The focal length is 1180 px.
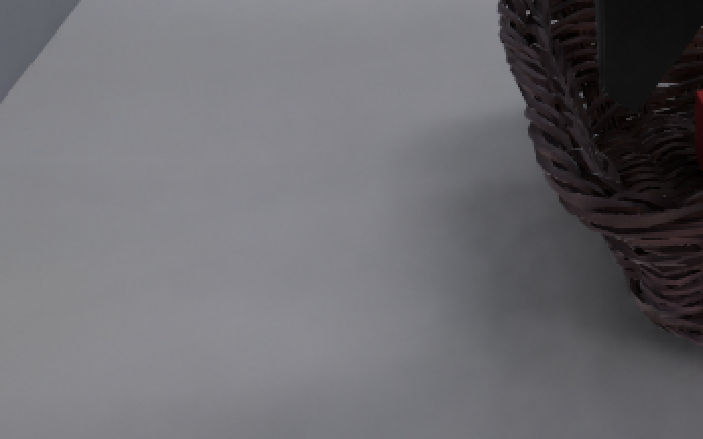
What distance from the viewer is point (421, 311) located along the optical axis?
41.1 cm

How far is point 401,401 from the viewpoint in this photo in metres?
0.374

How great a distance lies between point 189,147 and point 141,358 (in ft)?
0.457

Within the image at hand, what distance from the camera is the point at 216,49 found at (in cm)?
60.1

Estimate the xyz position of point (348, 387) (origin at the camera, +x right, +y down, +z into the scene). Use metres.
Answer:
(-0.001, 0.055, 0.383)

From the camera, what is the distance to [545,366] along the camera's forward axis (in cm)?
37.9

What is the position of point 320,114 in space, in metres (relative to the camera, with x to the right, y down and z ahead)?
(-0.013, -0.046, 0.535)

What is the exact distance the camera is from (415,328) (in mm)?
404

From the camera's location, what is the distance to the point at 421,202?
0.467m

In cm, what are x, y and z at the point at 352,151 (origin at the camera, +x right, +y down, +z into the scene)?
(0.1, -2.8, 50.6)

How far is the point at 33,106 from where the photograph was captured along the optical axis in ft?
1.880

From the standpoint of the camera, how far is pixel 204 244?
0.462 m

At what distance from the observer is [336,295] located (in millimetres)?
425
